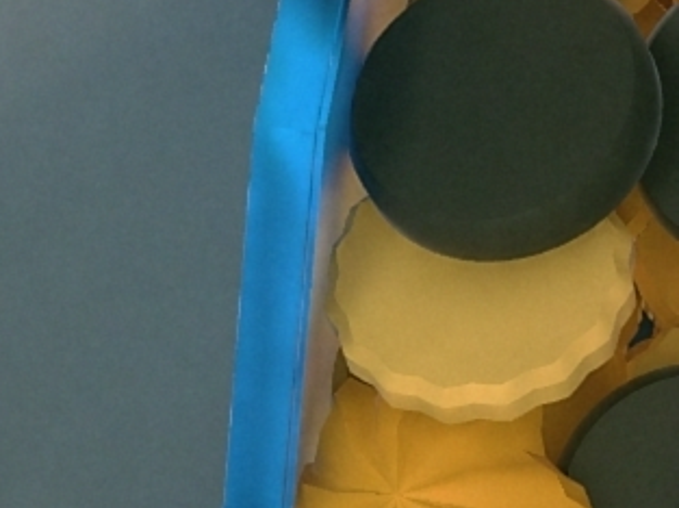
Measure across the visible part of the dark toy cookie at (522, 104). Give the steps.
Actual span ≈ 4.6 cm
Edges: (362, 185), (646, 43)
Span in pixels = sqrt((646 - 362)^2 + (185 - 43)^2) = 318 px
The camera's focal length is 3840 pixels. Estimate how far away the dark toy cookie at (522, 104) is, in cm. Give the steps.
Distance from the camera = focal length * actual span / span in pixels = 3840 * 4.6 / 318 = 55.5 cm
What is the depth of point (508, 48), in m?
0.559
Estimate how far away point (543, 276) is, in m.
0.554
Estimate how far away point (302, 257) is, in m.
0.541
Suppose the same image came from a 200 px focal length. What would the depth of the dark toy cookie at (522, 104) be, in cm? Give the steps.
Distance from the camera = focal length * actual span / span in pixels = 200 * 4.6 / 318 = 2.9 cm
